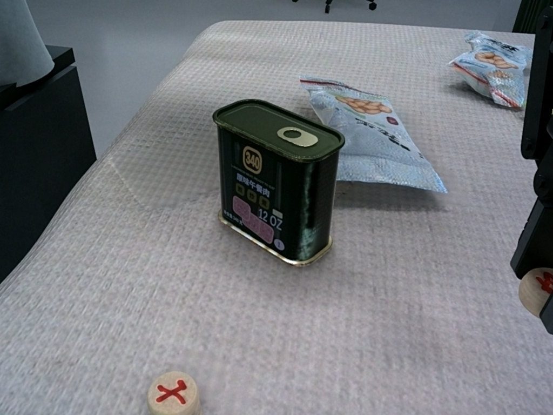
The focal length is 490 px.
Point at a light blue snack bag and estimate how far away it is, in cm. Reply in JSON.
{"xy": [486, 77], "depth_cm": 58.1}
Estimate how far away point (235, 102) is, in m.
0.36
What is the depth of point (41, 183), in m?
0.61
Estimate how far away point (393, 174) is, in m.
0.41
